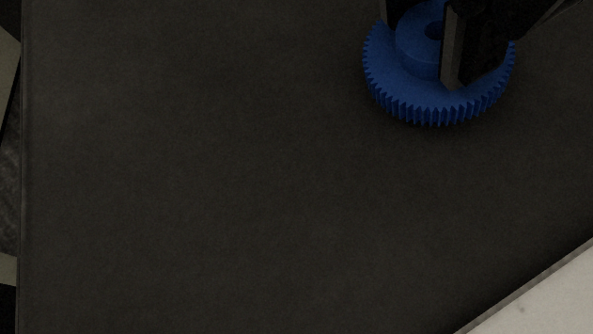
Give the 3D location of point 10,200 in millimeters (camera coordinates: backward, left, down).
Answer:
(-1251, 772, 102)

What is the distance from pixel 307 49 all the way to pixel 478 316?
0.483ft

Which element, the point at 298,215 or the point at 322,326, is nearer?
the point at 322,326

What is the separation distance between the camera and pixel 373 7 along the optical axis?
0.210 metres

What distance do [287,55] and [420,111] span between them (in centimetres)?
8.2

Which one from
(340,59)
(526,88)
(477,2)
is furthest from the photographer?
(340,59)

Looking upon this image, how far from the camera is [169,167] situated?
7.68 inches

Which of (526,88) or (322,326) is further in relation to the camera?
(526,88)

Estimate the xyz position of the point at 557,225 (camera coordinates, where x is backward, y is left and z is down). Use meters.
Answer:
(-0.135, -0.098, 0.021)

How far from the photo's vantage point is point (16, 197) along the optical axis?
1.253m

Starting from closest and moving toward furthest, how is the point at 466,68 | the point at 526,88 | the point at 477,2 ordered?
the point at 477,2
the point at 466,68
the point at 526,88

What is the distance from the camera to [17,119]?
1402 mm

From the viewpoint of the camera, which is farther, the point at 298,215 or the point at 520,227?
the point at 298,215

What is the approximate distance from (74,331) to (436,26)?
0.188 metres

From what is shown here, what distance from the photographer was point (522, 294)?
11.1 centimetres

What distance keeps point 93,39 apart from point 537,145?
9.37 inches

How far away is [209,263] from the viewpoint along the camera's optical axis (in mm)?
167

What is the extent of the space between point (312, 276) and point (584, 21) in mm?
169

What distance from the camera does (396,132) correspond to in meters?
0.172

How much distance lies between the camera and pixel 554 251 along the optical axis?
131 millimetres

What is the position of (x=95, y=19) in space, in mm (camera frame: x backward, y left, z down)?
(-259, 111, -83)

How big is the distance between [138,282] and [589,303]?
164mm

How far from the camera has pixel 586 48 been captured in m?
0.166
